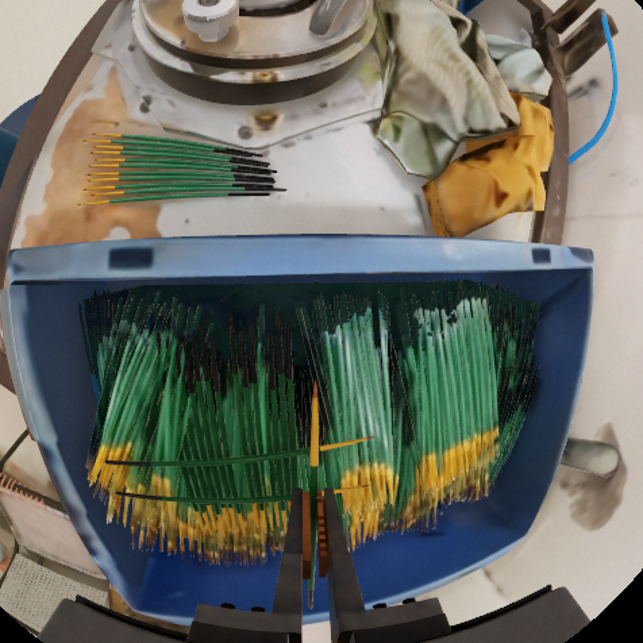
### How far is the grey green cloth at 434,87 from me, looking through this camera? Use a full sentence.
The camera is separated from the grey green cloth at 434,87 by 20.4 cm.

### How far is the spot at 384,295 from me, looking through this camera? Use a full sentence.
The camera is separated from the spot at 384,295 by 19.5 cm.

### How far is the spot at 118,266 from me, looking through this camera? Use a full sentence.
The camera is separated from the spot at 118,266 by 11.1 cm.

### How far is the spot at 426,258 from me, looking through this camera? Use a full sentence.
The camera is separated from the spot at 426,258 by 14.0 cm.

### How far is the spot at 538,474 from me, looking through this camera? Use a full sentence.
The camera is separated from the spot at 538,474 by 23.1 cm.

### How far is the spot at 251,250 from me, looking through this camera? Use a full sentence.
The camera is separated from the spot at 251,250 by 12.4 cm.

